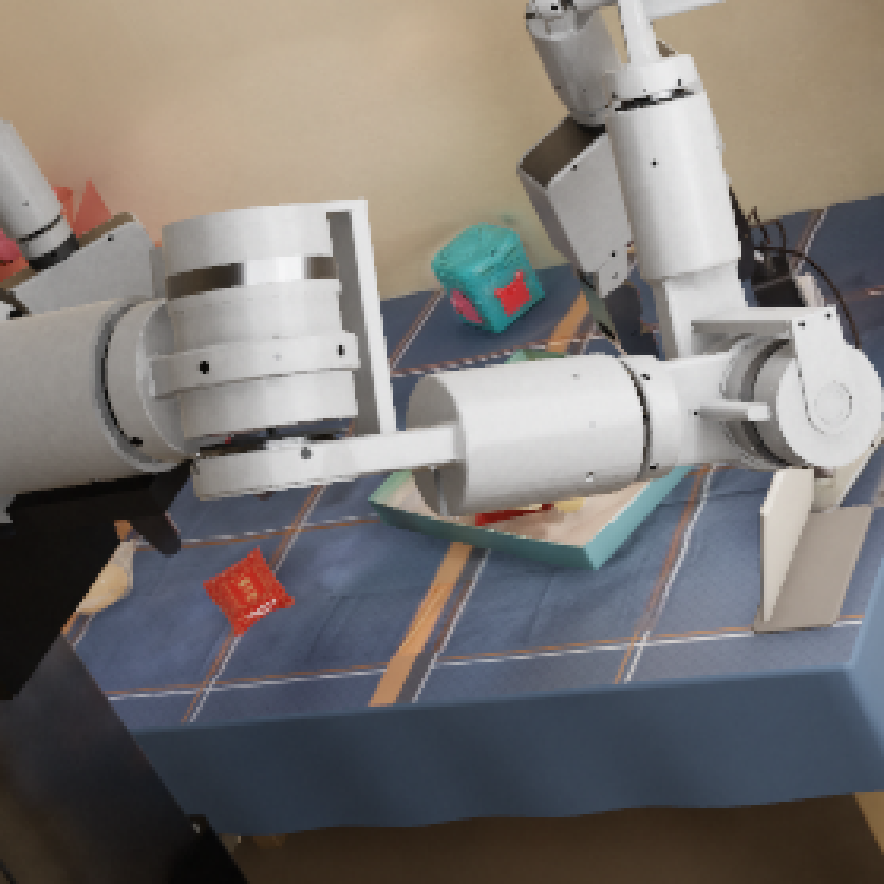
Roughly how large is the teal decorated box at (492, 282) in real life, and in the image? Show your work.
Actual span ≈ 10.9 cm
Opposite edges: (462, 231), (516, 321)
Span in the image = sqrt((516 - 462)^2 + (321 - 231)^2) = 105 px
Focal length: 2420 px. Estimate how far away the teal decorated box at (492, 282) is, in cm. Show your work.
Depth = focal length * actual span / span in the image = 2420 * 10.9 / 105 = 251.2 cm
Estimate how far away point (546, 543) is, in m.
2.06
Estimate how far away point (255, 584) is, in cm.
224.2
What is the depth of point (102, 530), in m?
1.76
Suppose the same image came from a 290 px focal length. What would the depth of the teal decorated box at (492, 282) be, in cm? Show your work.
Depth = focal length * actual span / span in the image = 290 * 10.9 / 105 = 30.1 cm
